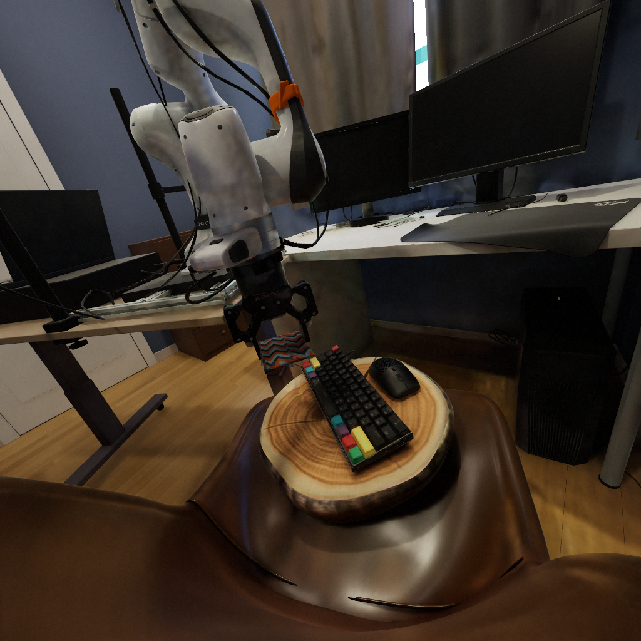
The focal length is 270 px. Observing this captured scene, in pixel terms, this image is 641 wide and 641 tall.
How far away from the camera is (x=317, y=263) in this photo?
131.1cm

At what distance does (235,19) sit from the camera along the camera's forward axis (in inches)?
13.70

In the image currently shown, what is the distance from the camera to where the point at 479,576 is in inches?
12.50

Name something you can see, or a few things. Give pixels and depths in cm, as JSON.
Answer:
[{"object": "black keyboard", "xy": [372, 416], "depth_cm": 43.9}, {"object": "black monitor", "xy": [548, 96], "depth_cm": 81.8}, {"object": "computer mouse", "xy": [389, 369], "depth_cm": 52.4}]

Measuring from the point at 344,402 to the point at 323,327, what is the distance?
2.924 feet

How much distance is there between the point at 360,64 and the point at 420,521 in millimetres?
1720

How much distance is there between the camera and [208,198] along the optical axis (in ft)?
1.13

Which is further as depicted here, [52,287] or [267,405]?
[52,287]

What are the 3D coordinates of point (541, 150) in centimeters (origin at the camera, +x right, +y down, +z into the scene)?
(69.1, -53.2, 86.0)

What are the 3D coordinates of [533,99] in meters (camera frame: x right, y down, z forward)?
(0.654, -0.677, 0.842)

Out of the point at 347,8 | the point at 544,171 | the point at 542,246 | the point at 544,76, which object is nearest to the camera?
the point at 542,246

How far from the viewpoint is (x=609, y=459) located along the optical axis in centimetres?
75.5

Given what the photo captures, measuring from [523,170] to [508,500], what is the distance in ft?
4.25

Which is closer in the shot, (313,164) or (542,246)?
(313,164)

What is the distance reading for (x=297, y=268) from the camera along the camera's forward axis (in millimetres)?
1208

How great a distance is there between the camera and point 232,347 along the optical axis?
7.147ft

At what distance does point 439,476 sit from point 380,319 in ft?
5.01

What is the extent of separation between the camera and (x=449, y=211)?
1.12m
